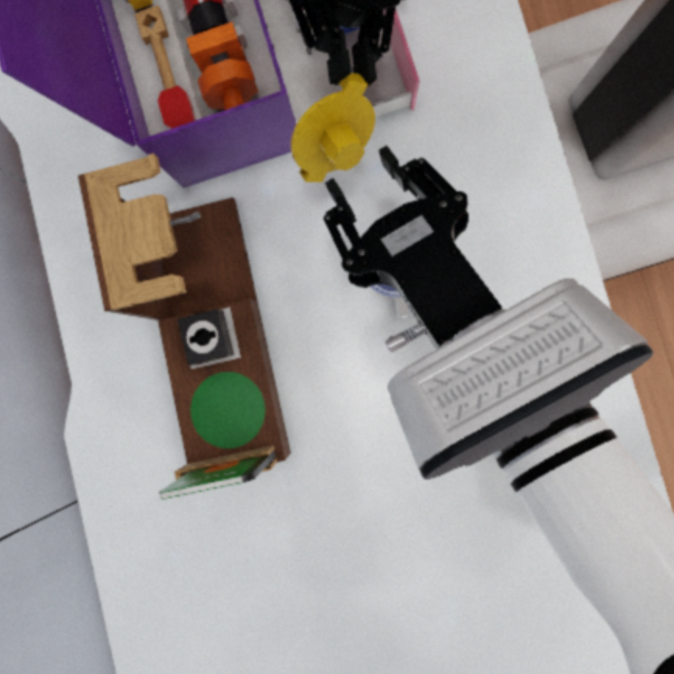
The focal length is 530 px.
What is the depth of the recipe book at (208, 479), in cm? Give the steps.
Actual size: about 9.0 cm
Edge pixels: (160, 491), (267, 465)
Size in pixels = sqrt((267 - 160)^2 + (491 - 465)^2) = 110 px
Depth = focal length * actual size / size in pixels = 530 * 9.0 / 110 = 43.4 cm
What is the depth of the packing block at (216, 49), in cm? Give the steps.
Actual size: about 4.5 cm
Edge pixels: (193, 58), (239, 41)
Size in pixels = sqrt((239 - 193)^2 + (58 - 41)^2) = 49 px
Depth = focal length * actual size / size in pixels = 530 * 4.5 / 49 = 48.7 cm
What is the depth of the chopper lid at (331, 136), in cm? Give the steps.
Actual size: about 6.8 cm
Edge pixels: (298, 165), (370, 104)
Size in pixels = sqrt((370 - 298)^2 + (165 - 104)^2) = 94 px
Depth = focal length * actual size / size in pixels = 530 * 6.8 / 94 = 38.3 cm
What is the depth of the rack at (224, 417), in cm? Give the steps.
Actual size: about 29.7 cm
Edge pixels: (147, 154), (216, 466)
Size in pixels = sqrt((216 - 147)^2 + (466 - 154)^2) = 320 px
Depth = focal length * actual size / size in pixels = 530 * 29.7 / 320 = 49.2 cm
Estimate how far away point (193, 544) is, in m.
0.565
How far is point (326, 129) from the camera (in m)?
0.384
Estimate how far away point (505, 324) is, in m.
0.210
